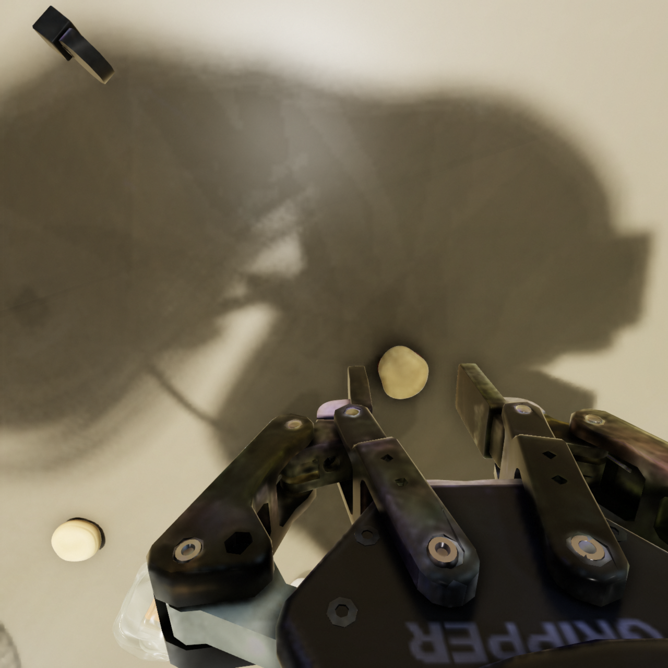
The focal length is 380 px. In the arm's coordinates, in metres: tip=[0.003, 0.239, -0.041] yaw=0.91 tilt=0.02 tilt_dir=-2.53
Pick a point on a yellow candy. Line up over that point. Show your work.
Yellow candy: at (398, 368)
Going straight down, the gripper lands at: (407, 379)
Error right in the image ≈ -0.004 m
Error up in the image ≈ 0.006 m
Image right, in the arm's axes = (cos(yaw), sin(yaw)) = (cos(0.91), sin(0.91)) = (0.614, 0.790)
Image up, in the arm's axes = (-sin(yaw), cos(yaw)) = (-0.790, 0.614)
Move = error right × image right + error up × image up = -0.004 × (0.614, 0.790) + 0.006 × (-0.790, 0.614) = (-0.007, 0.001) m
Target = tip + move = (0.003, 0.239) + (-0.007, 0.001) = (-0.004, 0.240) m
Distance to move = √((-0.007)² + 0.001²) = 0.007 m
Already lined up (within 0.02 m)? 0.007 < 0.02, so yes
